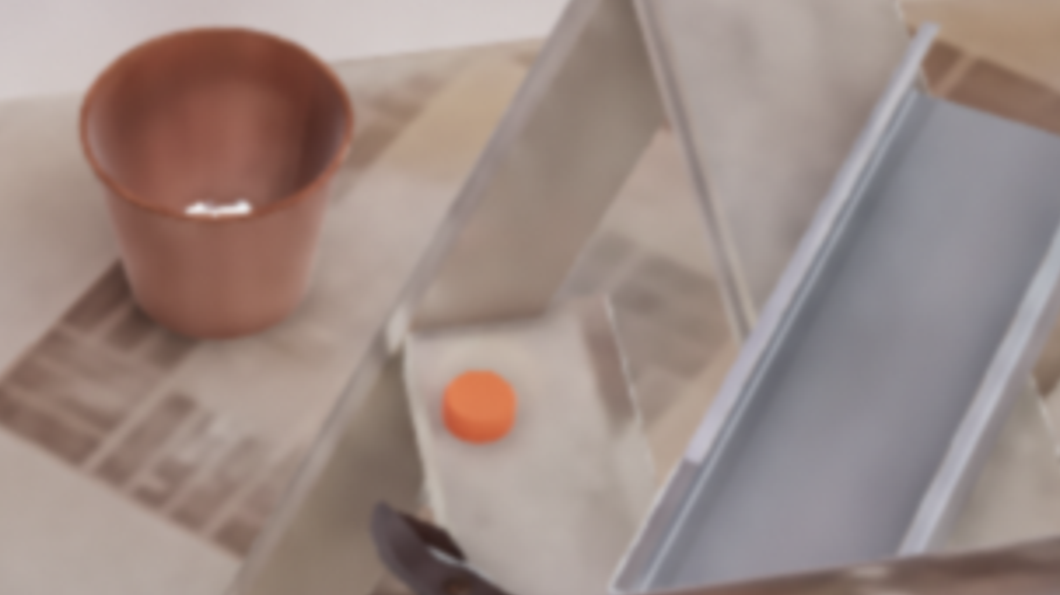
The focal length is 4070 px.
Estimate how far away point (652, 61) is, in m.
1.432
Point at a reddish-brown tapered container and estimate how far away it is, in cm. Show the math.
Position in the image: (218, 148)
Endpoints: (216, 28), (216, 339)
Size in the image = 339 - 28 = 311 px
True size ≈ 14.6 cm
Depth = focal length · true size / size in the image = 4070 · 14.6 / 311 = 191.1 cm
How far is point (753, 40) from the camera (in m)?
1.398
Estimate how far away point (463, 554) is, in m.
1.521
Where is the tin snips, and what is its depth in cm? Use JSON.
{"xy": [463, 589], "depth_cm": 149.7}
